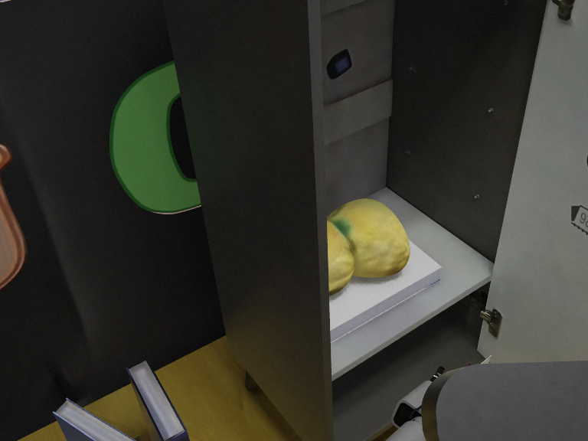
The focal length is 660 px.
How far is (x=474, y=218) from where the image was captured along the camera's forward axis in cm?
108.9

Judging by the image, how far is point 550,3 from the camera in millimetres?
773

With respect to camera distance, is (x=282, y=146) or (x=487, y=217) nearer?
(x=282, y=146)

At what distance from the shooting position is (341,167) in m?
1.161

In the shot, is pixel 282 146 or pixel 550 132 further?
pixel 550 132

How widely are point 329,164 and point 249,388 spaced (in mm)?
492

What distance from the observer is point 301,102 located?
63.4 centimetres

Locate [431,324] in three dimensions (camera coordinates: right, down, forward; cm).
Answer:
(26.3, 19.9, 125.7)

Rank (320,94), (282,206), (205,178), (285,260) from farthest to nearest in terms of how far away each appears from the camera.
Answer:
(205,178) > (285,260) > (282,206) > (320,94)

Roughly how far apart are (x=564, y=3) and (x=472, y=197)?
38.3 cm

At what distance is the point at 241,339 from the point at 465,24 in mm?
634

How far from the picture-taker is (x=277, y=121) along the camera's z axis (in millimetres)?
692

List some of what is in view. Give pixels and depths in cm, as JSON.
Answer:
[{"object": "dark blue book", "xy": [157, 397], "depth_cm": 101.0}]

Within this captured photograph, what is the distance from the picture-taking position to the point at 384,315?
3.348ft

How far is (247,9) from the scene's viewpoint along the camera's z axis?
2.119 ft

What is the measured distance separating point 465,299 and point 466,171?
0.891ft

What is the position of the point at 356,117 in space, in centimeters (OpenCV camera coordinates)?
(10.5, -17.4, 110.9)

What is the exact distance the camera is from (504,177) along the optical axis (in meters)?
0.989
